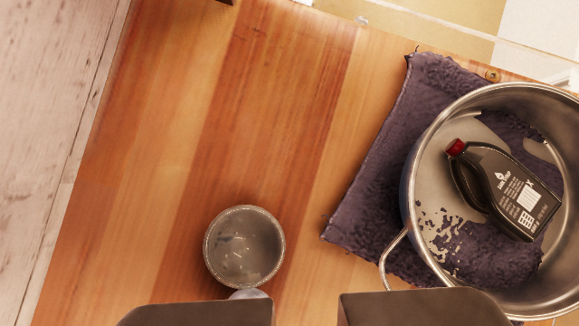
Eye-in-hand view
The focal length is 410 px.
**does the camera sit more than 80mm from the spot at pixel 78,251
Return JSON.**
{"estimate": true}

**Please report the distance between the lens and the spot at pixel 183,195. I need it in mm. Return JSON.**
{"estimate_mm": 189}

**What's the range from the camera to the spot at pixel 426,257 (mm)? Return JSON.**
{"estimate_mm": 158}

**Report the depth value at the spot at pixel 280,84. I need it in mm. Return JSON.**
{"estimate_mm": 195}

